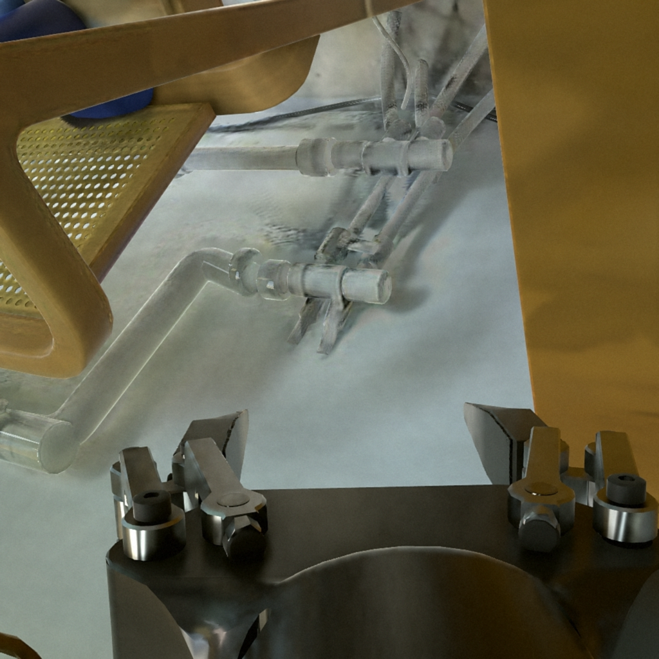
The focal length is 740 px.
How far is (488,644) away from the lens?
0.240 ft

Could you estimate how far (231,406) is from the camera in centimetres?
74.6

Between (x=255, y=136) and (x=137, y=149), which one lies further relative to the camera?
(x=255, y=136)

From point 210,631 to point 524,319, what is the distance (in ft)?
0.57

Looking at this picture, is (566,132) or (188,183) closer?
(566,132)

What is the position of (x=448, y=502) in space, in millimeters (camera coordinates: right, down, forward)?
(22, 32, 137)

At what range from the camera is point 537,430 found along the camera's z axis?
0.16 m

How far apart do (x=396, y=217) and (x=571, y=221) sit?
639 millimetres

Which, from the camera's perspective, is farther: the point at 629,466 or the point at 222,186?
the point at 222,186

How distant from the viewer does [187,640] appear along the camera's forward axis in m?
0.10

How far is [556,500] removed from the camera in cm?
12.0

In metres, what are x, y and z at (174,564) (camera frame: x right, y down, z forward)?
(-0.024, 0.037, 0.115)

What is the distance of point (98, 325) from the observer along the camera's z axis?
0.53 metres

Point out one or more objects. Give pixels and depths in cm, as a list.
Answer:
- wooden chair [176, 48]: 56.4 cm

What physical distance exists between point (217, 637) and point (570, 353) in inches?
7.16

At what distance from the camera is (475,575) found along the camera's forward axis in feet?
0.29

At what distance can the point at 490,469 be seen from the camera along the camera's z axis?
0.20m
